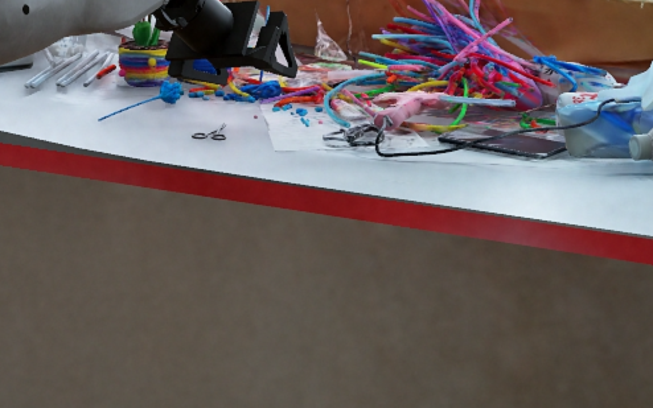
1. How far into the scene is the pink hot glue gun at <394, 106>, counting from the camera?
3.9 m.
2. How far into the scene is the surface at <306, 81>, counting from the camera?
4.2 m.
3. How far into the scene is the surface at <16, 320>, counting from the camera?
4.9 m.
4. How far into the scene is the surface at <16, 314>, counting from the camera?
4.9 m.
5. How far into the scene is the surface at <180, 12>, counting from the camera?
3.4 m.
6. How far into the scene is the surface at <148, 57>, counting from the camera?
4.2 m.
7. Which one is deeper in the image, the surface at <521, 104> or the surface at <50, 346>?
The surface at <50, 346>.
